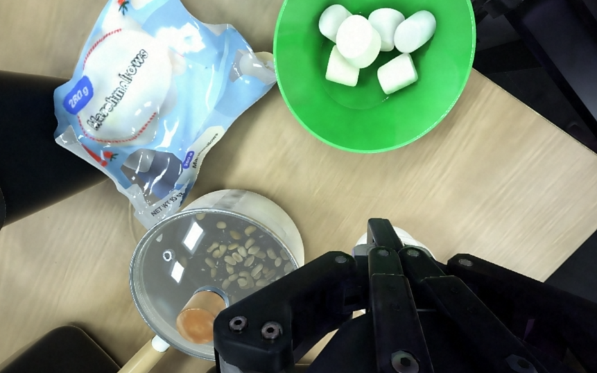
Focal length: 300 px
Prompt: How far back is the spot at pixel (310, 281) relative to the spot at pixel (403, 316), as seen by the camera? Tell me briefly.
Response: Around 2.4 centimetres deeper.

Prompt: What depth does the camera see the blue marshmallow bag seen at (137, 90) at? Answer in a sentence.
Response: It's 25.0 centimetres away.

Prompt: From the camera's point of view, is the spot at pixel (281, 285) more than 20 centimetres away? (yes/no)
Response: No.

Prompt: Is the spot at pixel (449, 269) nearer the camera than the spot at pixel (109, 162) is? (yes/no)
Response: Yes.

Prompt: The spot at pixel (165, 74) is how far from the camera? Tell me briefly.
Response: Looks like 25.2 centimetres.

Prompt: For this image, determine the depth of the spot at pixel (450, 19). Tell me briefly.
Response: 24.0 centimetres.

